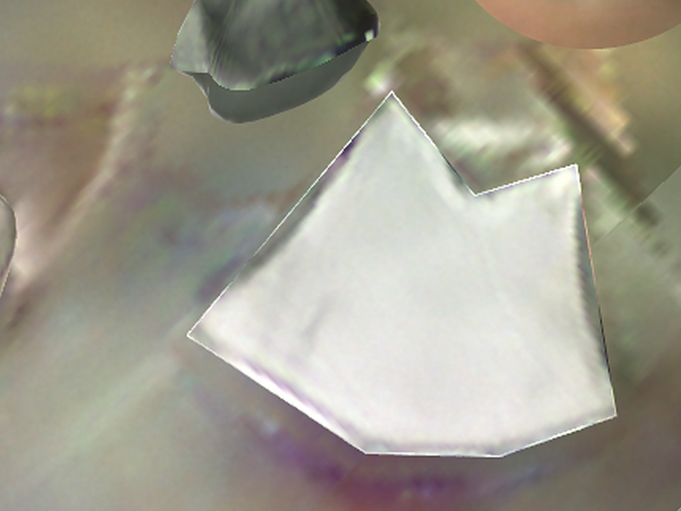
I need to know: is the white scrap near (429,315) over 70 inches from the camera?
A: Yes
B: No
-> B
If I drew a straight line from the white scrap near (429,315) to the spot at (284,45), how long would it be?
A: 4 inches
B: 7 inches
C: 15 inches
D: 2 inches
-> A
Is the spot at (591,420) less than 60 inches out from the lens?
A: Yes
B: No
-> A
I want to know how far the spot at (406,239) is from the camera.
A: 112 inches
B: 23 inches
C: 39 inches
D: 66 inches
-> C
